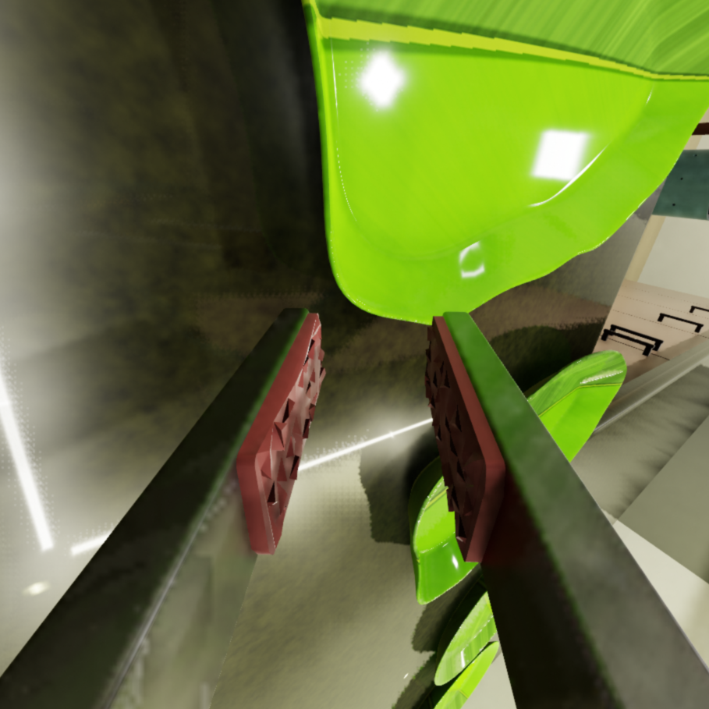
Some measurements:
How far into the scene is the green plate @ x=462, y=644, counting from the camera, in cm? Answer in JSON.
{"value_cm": 43.1}
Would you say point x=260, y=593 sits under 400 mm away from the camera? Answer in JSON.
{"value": true}
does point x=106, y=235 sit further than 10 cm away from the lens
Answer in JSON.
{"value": false}
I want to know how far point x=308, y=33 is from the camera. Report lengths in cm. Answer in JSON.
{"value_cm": 5.9}
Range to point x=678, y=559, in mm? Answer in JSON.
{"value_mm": 930}
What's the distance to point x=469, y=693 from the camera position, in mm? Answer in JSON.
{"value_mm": 554}
